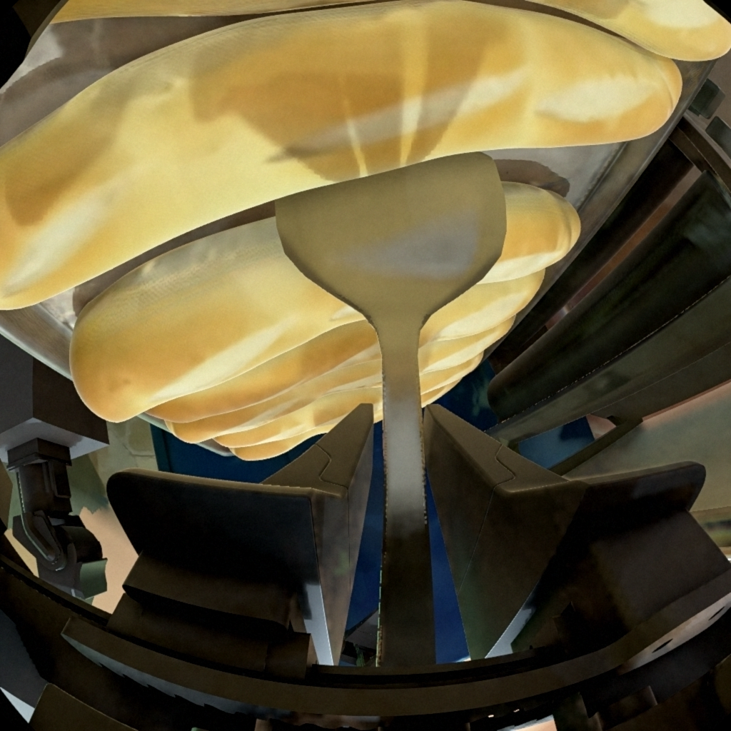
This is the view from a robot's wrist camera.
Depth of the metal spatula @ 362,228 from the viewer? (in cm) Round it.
From the viewpoint of this photo, the metal spatula @ 362,228 is 13 centimeters away.
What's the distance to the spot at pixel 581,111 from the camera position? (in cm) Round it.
By my estimate, the spot at pixel 581,111 is 9 centimeters from the camera.
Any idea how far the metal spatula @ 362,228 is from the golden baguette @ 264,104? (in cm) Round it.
Taking depth into account, the metal spatula @ 362,228 and the golden baguette @ 264,104 are 7 centimeters apart.
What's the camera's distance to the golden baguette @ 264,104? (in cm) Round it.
From the viewpoint of this photo, the golden baguette @ 264,104 is 7 centimeters away.
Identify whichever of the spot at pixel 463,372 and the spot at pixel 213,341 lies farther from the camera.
Of the spot at pixel 463,372 and the spot at pixel 213,341, the camera is farther from the spot at pixel 463,372.
